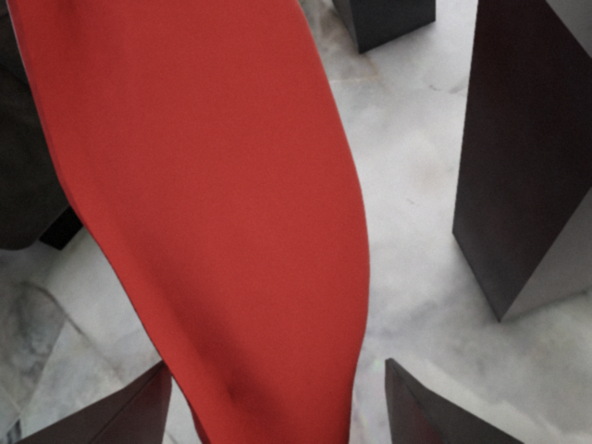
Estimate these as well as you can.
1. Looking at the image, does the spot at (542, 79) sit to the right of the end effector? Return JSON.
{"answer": true}
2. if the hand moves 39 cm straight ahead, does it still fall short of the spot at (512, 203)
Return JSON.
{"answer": false}
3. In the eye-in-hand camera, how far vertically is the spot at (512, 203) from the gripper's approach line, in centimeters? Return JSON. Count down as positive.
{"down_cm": -5.5}
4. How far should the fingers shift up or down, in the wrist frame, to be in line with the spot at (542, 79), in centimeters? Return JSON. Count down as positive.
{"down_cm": -12.9}
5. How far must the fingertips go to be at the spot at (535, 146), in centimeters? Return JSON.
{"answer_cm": 25.2}
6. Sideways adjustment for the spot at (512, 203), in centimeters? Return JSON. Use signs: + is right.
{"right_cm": 18.8}
